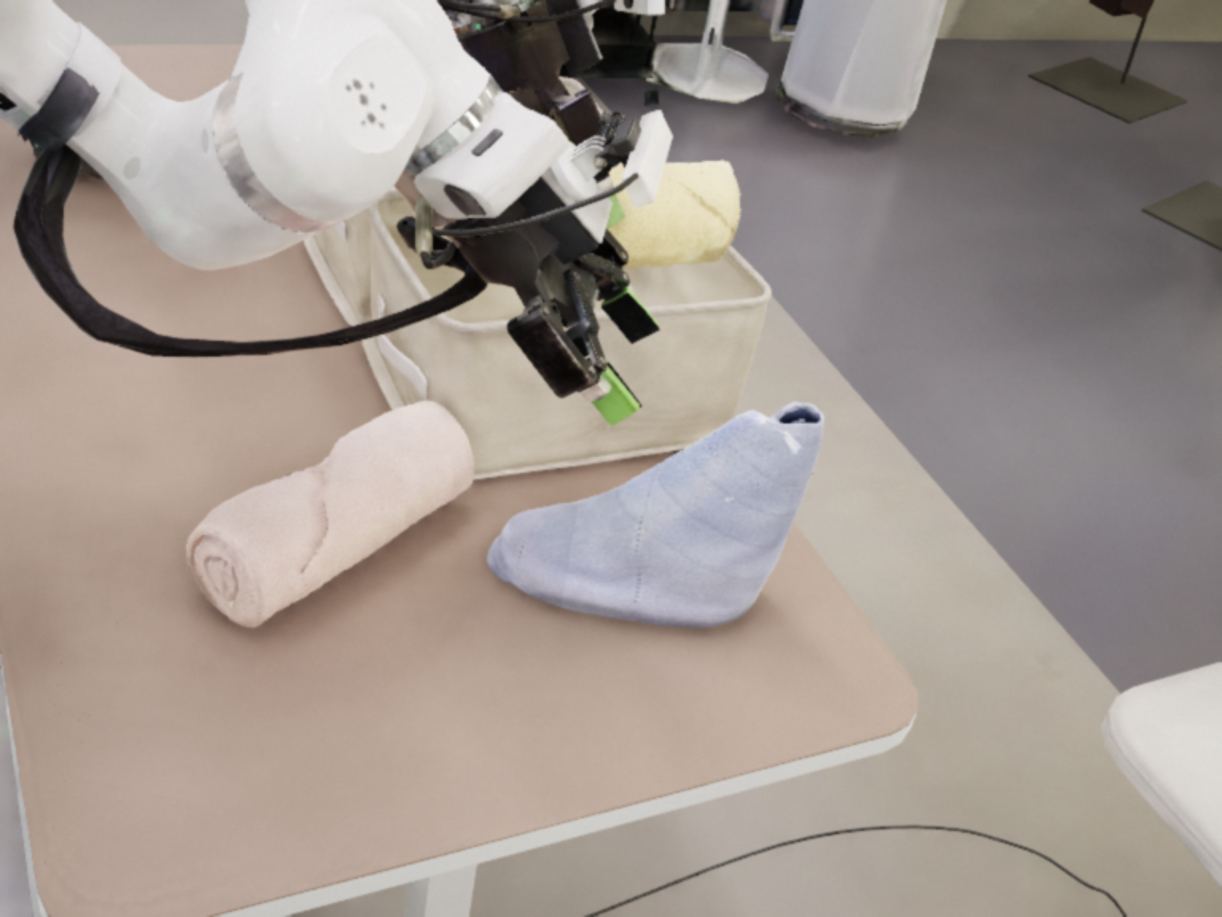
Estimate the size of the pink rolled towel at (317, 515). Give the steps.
Actual size ≈ 22.6 cm
Endpoints: (200, 588), (461, 427)
Size in the image = √((461 − 200)² + (588 − 427)²) = 307 px
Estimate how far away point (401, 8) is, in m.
0.806
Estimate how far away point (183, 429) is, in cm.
115.1
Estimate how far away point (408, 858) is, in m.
0.860
